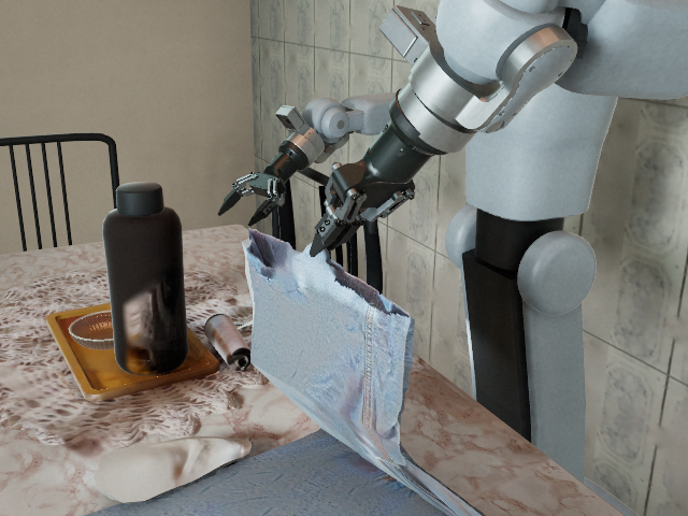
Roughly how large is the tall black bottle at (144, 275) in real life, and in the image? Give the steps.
Physical size ≈ 24.8 cm
Edges: (141, 216), (151, 376)
Size in the image = √((151 − 141)² + (376 − 216)²) = 160 px
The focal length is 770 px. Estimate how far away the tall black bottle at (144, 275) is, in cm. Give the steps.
Depth = focal length × physical size ÷ size in the image = 770 × 24.8 ÷ 160 = 119.3 cm
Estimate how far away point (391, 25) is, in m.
0.663
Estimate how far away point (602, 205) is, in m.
1.744
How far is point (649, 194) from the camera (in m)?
1.618
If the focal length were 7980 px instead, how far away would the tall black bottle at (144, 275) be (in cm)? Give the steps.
Depth = focal length × physical size ÷ size in the image = 7980 × 24.8 ÷ 160 = 1236.9 cm
